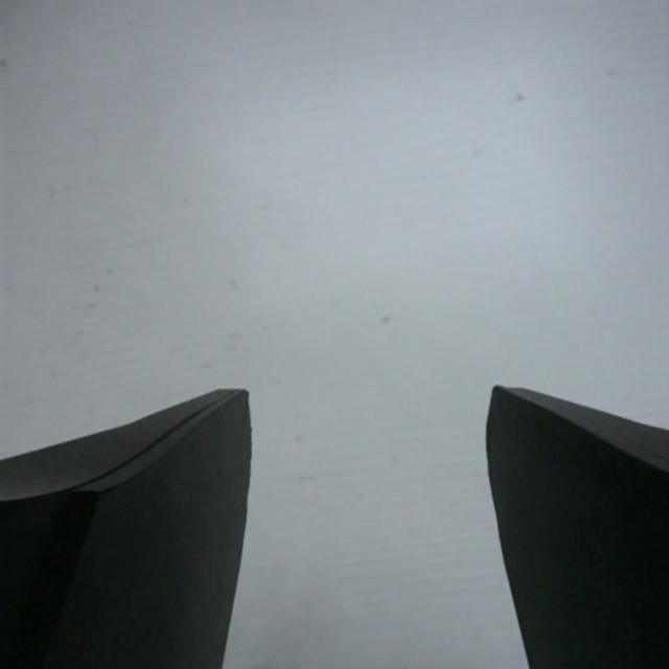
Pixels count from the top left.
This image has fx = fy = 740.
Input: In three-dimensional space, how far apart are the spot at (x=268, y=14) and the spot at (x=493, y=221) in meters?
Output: 0.118
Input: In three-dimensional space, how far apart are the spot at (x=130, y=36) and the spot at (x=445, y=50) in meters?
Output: 0.121
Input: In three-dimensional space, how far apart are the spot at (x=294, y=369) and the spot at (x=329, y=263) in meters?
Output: 0.041
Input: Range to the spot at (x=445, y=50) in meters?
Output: 0.283
